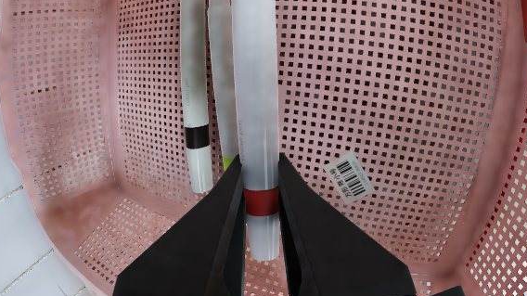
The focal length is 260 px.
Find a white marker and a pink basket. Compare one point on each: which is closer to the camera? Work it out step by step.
White marker: pixel (260, 223), depth: about 10.3 cm
Pink basket: pixel (58, 212), depth: about 15.5 cm
Compare the depths: 10.3 < 15.5
Closer: white marker
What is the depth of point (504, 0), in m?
0.080
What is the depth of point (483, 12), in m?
0.087
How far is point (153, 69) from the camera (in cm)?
15.9
